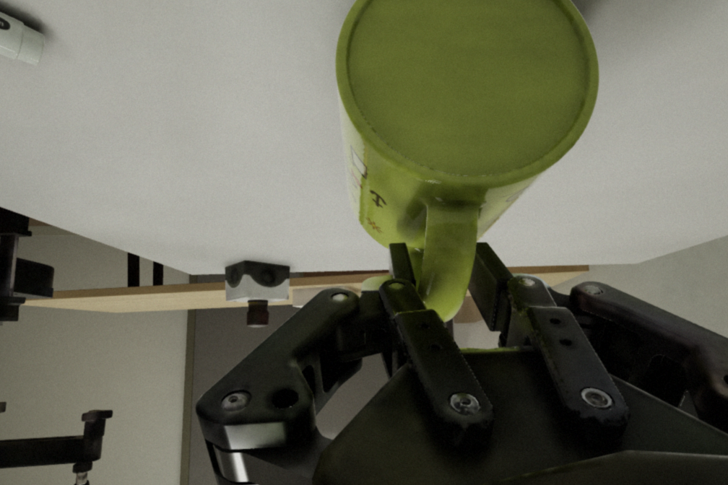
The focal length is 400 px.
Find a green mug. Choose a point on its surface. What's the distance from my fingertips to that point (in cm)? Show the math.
Where the fingertips would meet: pixel (437, 263), depth ~ 17.4 cm
Green mug: pixel (450, 123), depth ~ 12.3 cm
Ahead = object depth - fingertip depth = 12.3 - 17.4 = -5.1 cm
Right of the fingertips ~ -0.4 cm
Down from the fingertips ~ -4.1 cm
Straight-line distance = sqrt(ahead**2 + right**2 + down**2) = sqrt((-5.1)**2 + (-0.4)**2 + (-4.1)**2) = 6.6 cm
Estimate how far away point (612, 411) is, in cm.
7.3
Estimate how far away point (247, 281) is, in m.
0.605
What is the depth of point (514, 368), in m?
0.094
